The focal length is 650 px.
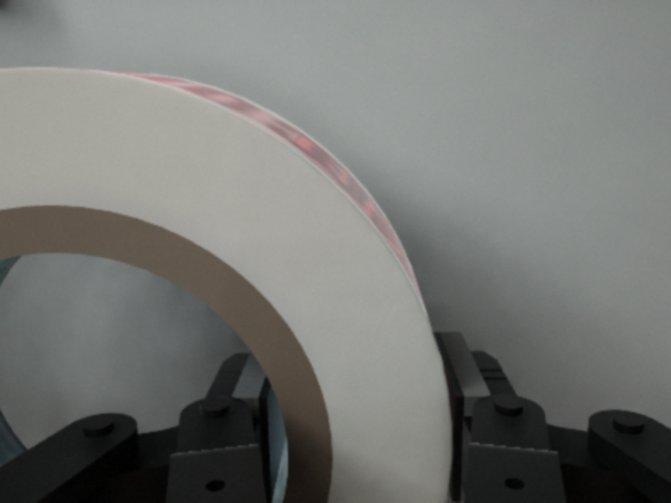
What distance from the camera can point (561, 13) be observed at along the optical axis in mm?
170

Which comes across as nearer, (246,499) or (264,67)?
(246,499)

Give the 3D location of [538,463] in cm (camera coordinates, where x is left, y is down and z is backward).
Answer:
(-2.7, 2.8, -8.7)

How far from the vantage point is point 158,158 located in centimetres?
11.0

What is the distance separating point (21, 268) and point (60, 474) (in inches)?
4.35

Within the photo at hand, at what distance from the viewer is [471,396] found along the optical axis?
0.12m

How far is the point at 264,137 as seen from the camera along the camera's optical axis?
0.11m

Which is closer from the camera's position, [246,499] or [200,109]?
[246,499]

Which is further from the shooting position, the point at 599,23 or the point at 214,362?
the point at 214,362

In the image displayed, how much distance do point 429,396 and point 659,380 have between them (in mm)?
110

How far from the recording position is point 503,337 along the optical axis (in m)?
0.19

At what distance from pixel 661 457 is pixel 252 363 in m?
0.08

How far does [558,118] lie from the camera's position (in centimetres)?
17.6

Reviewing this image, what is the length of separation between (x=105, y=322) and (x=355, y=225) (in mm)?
111

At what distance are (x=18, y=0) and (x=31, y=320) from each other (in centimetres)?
8.8

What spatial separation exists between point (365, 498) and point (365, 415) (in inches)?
0.68

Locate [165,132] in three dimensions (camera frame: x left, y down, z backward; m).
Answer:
(0.028, -0.020, -0.109)

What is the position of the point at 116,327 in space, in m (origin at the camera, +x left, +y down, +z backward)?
(0.064, 0.022, -0.194)

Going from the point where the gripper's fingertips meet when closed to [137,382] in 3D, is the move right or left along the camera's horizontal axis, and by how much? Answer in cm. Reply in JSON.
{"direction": "left", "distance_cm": 6.5}

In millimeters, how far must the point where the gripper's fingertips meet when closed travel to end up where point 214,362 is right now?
60

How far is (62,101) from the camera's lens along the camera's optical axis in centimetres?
10.8

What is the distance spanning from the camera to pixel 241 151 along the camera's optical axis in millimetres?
109

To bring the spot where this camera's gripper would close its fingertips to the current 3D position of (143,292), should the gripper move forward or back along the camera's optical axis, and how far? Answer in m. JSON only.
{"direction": "forward", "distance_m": 0.039}

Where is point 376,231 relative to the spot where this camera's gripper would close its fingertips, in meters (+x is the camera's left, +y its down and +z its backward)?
(-0.001, -0.034, 0.039)

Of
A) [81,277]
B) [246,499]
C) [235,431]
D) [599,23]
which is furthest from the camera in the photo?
[81,277]

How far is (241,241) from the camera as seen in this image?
0.11 m

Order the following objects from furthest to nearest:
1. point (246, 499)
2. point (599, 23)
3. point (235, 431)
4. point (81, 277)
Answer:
point (81, 277) → point (599, 23) → point (235, 431) → point (246, 499)
